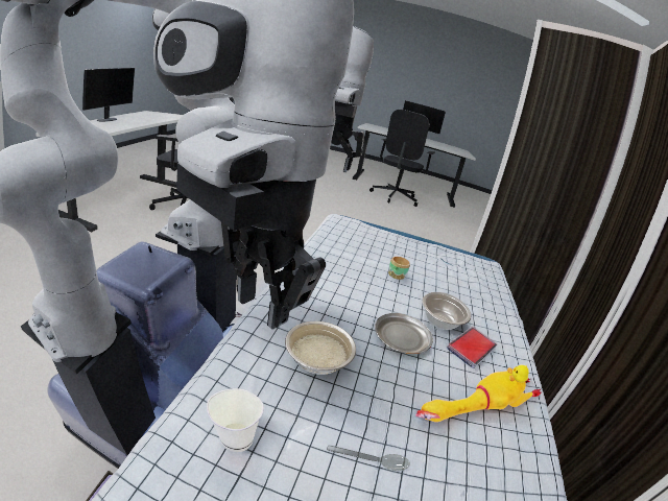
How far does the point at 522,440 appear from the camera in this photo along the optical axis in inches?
20.24

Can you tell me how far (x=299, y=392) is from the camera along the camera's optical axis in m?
0.562

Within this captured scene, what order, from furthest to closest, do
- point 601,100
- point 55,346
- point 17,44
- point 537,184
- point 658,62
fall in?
point 537,184
point 601,100
point 658,62
point 55,346
point 17,44

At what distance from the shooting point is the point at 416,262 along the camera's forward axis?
1.098 metres

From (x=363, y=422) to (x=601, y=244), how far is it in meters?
1.031

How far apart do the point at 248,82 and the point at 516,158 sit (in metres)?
1.354

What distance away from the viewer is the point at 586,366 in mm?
771

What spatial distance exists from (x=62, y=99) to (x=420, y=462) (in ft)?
2.598

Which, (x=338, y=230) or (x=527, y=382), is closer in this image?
(x=527, y=382)

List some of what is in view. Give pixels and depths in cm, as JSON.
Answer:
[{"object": "white cup", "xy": [240, 414], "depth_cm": 46.7}, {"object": "spoon", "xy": [400, 459], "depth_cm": 46.4}, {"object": "red flat box", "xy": [474, 354], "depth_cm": 71.1}, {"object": "silver metal plate", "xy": [406, 340], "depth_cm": 74.1}, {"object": "empty silver bowl", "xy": [453, 310], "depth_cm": 85.2}, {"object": "metal bowl", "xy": [333, 329], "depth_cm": 67.3}]

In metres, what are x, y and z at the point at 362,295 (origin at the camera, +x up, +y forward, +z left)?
(-0.117, 0.871, -0.074)

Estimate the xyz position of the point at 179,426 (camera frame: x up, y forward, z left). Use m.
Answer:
(-0.274, 0.444, 0.242)

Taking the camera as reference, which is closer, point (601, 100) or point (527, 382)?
point (527, 382)

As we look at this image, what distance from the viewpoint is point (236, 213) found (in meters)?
0.226

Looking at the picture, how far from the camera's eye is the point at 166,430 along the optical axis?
16.99 inches

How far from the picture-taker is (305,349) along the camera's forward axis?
2.086ft

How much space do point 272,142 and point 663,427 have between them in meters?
0.876

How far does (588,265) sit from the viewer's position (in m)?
1.030
